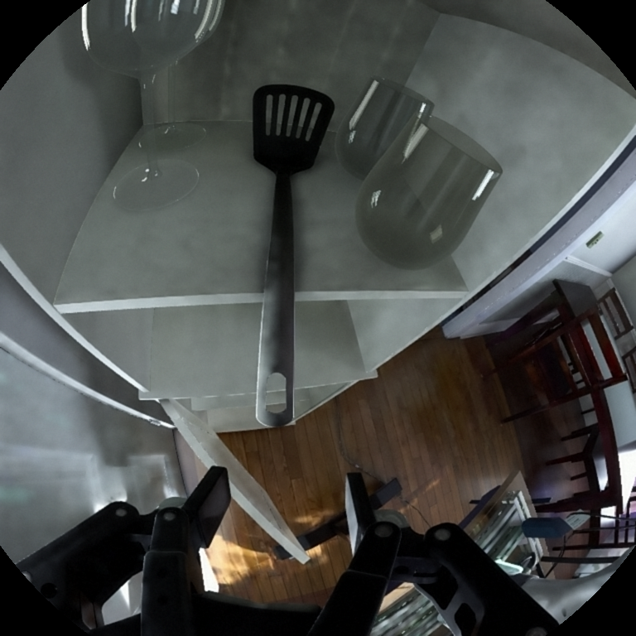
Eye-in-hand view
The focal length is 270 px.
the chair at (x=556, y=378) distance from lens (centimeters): 119.6
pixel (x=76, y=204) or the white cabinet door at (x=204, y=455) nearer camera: pixel (x=76, y=204)
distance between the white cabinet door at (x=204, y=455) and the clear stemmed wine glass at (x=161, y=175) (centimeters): 35.1
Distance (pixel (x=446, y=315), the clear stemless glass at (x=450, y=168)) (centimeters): 18.2
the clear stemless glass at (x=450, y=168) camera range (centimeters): 12.3
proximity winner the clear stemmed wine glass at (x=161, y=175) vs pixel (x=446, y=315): clear stemmed wine glass at (x=161, y=175)
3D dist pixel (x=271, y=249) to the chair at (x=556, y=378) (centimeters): 189.5
